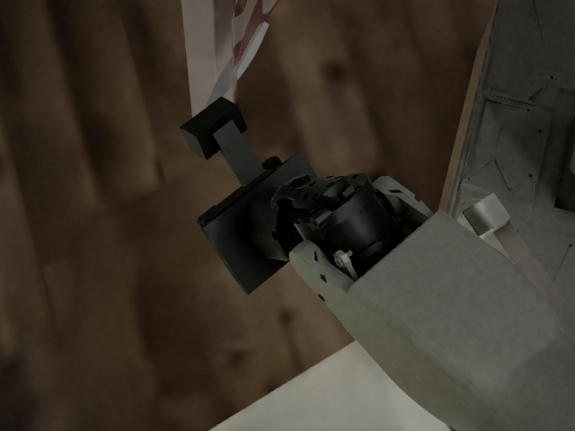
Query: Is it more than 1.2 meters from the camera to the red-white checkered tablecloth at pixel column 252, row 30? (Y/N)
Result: Y
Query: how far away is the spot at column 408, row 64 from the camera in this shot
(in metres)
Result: 2.01
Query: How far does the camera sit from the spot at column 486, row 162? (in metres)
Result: 1.71
